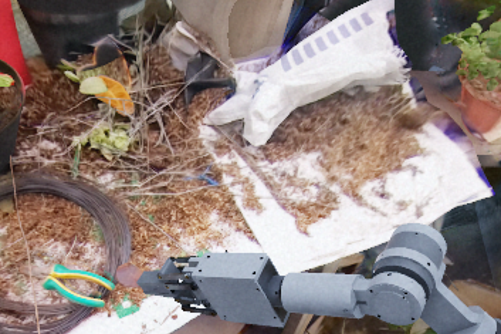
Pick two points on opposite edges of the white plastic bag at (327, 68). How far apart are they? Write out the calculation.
True span ≈ 41.8 cm
Opposite edges: (207, 126), (397, 36)
Span in pixels = sqrt((397 - 207)^2 + (126 - 36)^2) = 210 px
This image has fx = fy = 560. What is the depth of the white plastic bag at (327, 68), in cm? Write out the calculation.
Distance = focal length * true span / span in pixels = 560 * 41.8 / 210 = 111.5 cm
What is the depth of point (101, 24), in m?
1.076
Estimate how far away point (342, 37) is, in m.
1.091
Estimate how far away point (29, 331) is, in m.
0.861
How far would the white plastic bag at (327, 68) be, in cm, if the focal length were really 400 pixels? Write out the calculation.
Distance = focal length * true span / span in pixels = 400 * 41.8 / 210 = 79.6 cm
